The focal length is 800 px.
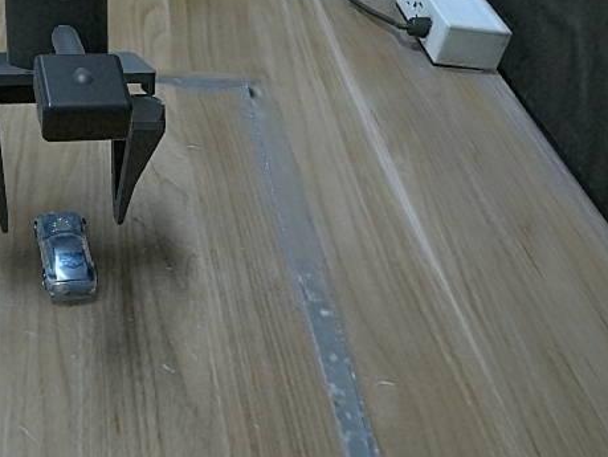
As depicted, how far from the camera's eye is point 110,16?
0.766 metres

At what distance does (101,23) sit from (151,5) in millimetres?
387

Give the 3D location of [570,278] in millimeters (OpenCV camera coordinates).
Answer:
(196, 37, 611)

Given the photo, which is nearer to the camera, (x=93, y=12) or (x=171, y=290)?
(x=93, y=12)

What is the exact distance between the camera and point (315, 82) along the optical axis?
0.752m

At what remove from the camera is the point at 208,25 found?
31.24 inches

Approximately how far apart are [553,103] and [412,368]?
0.419 metres

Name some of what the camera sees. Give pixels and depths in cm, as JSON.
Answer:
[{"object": "blue grey toy car", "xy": [69, 229], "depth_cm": 50.7}]

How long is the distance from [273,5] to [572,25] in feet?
0.985

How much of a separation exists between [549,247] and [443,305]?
0.127 m

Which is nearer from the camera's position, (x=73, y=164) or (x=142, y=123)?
(x=142, y=123)

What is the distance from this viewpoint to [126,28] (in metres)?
0.755

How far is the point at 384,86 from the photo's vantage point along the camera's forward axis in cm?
77.4

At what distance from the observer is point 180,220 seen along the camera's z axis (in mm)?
563

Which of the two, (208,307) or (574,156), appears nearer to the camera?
(208,307)

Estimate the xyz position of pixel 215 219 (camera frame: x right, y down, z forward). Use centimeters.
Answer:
(-6.4, -0.7, 57.2)

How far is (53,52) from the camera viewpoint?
1.374 ft

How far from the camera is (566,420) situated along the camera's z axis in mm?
504
